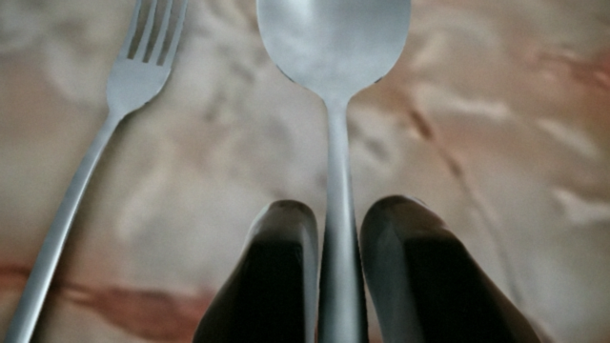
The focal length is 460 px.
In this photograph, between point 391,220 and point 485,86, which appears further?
point 485,86

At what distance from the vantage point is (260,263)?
0.230ft

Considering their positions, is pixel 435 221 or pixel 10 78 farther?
pixel 10 78

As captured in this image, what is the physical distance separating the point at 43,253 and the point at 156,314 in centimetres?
4.2

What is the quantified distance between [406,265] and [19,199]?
15.7 cm

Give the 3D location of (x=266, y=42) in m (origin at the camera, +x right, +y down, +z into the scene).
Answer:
(-0.010, -0.035, 0.124)

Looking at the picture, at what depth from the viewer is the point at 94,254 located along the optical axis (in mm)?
161

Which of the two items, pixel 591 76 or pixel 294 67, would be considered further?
pixel 591 76

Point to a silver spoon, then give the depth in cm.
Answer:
(314, 37), 13.0 cm

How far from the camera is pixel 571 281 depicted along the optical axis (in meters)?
0.155

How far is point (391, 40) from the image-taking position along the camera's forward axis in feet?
0.411

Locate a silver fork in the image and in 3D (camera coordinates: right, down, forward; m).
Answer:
(132, 84), at (-0.068, -0.035, 0.181)

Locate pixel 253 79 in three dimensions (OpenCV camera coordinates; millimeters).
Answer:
(-21, -37, 186)

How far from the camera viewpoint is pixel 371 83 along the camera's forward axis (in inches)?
4.66

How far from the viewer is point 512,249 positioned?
159 mm

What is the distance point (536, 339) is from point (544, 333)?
10.4cm

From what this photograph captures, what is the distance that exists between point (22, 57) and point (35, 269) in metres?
0.096

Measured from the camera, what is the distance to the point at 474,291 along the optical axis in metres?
0.064

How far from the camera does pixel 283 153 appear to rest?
0.174 meters
